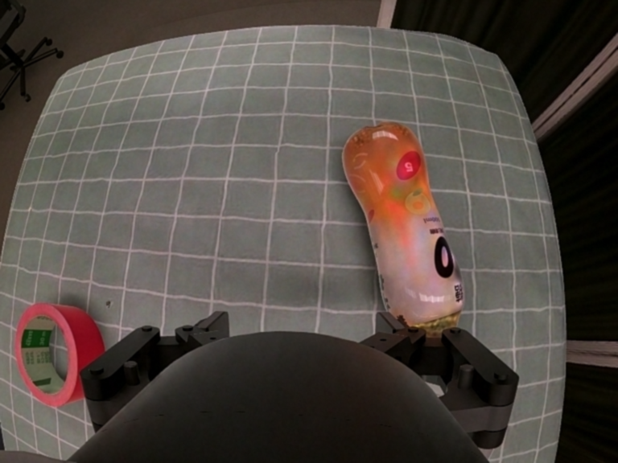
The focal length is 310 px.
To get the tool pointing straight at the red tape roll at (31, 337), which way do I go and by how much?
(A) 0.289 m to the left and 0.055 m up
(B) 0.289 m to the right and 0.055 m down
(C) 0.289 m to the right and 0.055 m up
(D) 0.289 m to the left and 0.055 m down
(D)
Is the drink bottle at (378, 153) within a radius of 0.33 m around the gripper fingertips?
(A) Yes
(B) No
(A)
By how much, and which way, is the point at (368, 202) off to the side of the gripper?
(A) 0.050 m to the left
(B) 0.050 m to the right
(B)
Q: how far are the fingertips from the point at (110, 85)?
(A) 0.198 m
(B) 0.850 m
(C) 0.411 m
(C)
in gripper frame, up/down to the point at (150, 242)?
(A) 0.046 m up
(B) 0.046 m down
(A)
